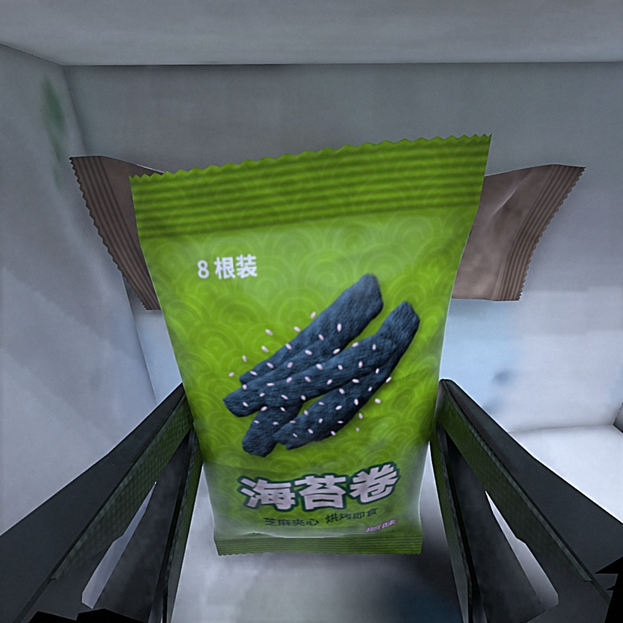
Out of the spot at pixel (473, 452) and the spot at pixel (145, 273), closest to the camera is the spot at pixel (473, 452).
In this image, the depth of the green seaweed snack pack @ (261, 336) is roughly 0.082 m.
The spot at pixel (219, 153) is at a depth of 0.150 m.
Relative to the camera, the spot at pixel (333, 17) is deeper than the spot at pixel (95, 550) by 0.028 m.
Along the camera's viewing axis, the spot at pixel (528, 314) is 0.194 m out.
